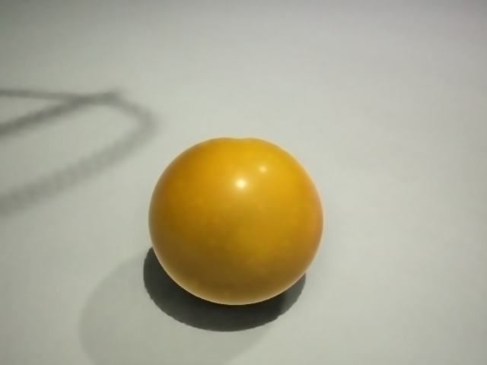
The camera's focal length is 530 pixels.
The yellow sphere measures 0.059 m across.
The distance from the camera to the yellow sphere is 0.164 m.
